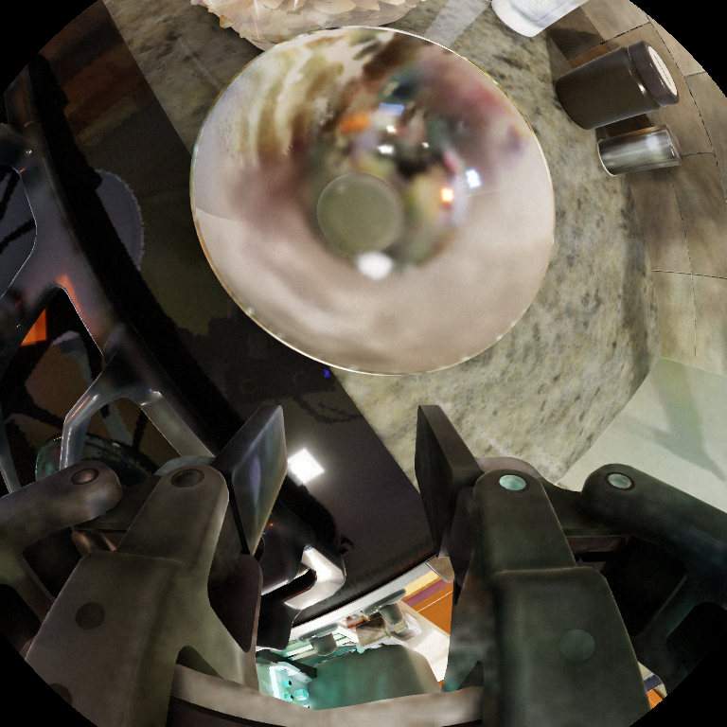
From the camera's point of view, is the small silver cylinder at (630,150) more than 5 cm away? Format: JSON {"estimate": true}
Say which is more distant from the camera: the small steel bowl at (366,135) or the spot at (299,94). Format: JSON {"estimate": "small steel bowl at (366,135)"}
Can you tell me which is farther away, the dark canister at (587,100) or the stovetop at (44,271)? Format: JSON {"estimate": "dark canister"}
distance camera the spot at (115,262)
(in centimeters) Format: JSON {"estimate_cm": 10.5}
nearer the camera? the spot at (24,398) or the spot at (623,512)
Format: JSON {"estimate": "spot at (623,512)"}
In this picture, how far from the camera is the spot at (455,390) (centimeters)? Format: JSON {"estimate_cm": 16.7}
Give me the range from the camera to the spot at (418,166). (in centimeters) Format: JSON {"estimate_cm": 12.3}
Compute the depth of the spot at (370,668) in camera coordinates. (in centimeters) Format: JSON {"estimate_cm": 35.9}
